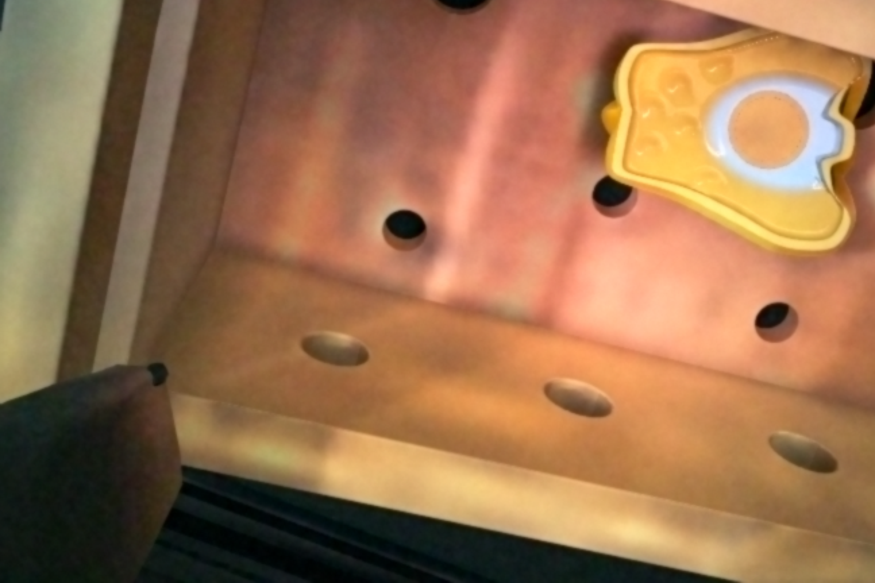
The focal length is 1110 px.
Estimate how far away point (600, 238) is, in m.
0.268
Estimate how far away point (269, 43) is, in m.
0.251
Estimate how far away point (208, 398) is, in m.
0.201
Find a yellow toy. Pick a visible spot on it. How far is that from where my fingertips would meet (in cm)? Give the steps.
Where the fingertips would meet: at (546, 398), depth ≈ 9.6 cm
Yellow toy: at (687, 122), depth ≈ 24.1 cm
Forward = object depth − fingertip depth = 24.1 − 9.6 = 14.5 cm
Right of the fingertips ≈ 3.4 cm
Down from the fingertips ≈ -3.3 cm
Total distance = √(forward² + right² + down²) = √(14.5² + 3.4² + (-3.3)²) = 15.3 cm
